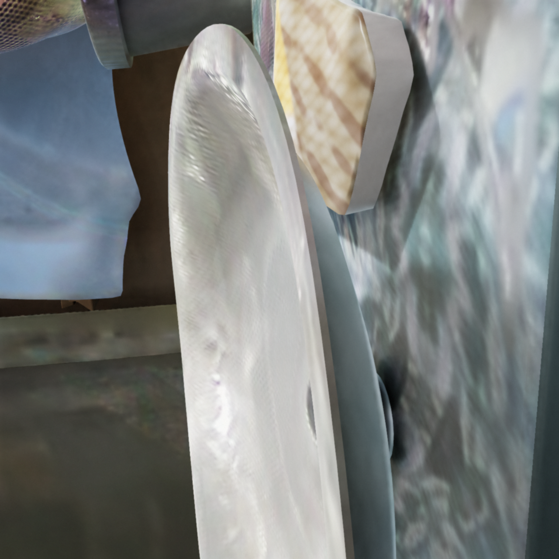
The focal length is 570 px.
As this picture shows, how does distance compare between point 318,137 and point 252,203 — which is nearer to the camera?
point 318,137

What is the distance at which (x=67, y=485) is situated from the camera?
33.36 inches

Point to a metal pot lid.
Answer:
[279,262]

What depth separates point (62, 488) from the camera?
2.778 feet

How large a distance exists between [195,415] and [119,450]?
0.59 meters

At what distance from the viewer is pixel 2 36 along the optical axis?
0.46 meters

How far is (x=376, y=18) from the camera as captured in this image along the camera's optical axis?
0.16 metres

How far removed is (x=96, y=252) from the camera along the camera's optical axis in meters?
0.66

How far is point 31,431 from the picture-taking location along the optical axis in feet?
2.67

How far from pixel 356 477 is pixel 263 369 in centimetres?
16.7

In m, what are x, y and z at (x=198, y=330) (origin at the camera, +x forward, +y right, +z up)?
(0.307, -0.044, -0.027)

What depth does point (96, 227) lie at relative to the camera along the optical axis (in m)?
0.67

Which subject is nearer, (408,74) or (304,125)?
(408,74)

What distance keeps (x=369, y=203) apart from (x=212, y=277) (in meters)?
0.12

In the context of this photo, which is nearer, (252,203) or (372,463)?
(372,463)

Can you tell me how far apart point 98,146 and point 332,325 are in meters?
0.64

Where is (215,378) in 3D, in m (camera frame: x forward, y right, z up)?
(0.306, -0.035, -0.053)

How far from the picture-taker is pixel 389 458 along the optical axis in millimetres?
125
